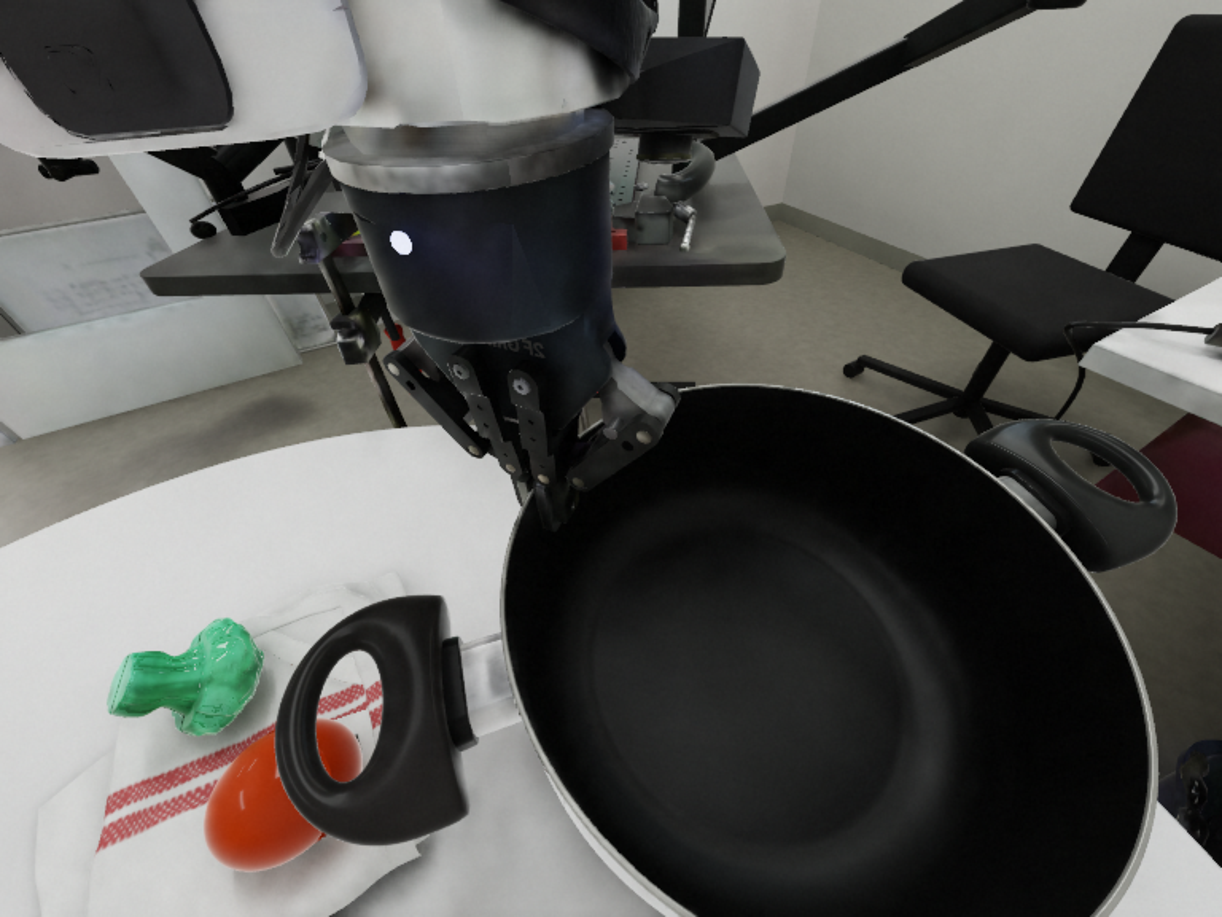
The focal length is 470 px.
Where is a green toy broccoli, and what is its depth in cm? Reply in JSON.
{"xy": [225, 682], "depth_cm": 23.9}
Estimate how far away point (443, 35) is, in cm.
8.3
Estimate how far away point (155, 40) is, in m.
0.079
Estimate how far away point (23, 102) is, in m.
0.079
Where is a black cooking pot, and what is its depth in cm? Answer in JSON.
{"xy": [828, 653], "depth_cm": 27.3}
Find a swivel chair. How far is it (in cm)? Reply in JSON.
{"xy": [1165, 132], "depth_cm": 106.3}
